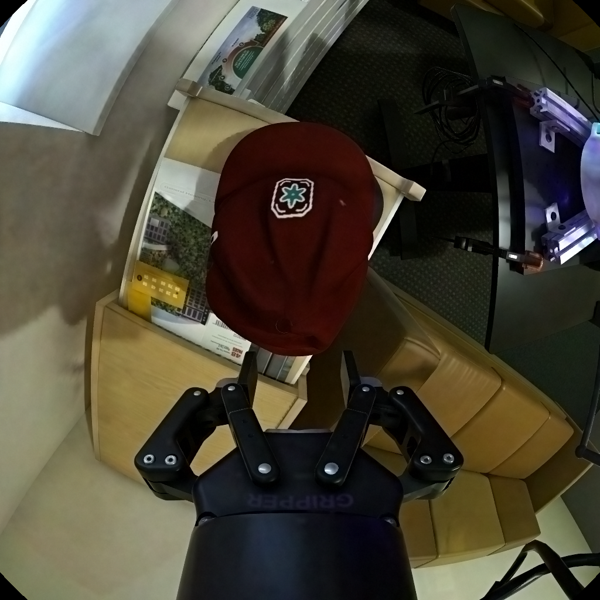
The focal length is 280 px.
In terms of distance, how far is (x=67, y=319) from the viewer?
1.384 ft

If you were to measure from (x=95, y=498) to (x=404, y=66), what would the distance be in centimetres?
178.5

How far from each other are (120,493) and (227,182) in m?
0.800

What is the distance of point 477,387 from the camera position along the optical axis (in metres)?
0.799

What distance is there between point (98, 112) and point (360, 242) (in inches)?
14.64

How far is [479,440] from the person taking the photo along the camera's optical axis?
0.911 meters

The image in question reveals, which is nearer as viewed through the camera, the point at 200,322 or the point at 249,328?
the point at 249,328

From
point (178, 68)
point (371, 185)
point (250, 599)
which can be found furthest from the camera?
point (178, 68)

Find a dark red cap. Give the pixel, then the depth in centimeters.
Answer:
(282, 218), 25.1 centimeters

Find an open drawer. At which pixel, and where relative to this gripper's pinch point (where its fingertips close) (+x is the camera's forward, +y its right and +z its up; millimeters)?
(228, 120), offset (132, -99, 289)

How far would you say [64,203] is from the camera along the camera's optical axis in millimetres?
285

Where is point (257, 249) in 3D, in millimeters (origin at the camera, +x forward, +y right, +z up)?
(264, -41, 49)

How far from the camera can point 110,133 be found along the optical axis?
0.300 m

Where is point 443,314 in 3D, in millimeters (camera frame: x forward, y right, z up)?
(1193, 672, -67)

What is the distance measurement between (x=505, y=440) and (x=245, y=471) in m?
1.395

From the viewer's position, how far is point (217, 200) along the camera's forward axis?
31.0 cm

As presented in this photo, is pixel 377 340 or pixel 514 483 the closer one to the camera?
pixel 377 340

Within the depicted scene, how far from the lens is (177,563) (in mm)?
429

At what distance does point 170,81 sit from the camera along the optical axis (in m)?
0.346
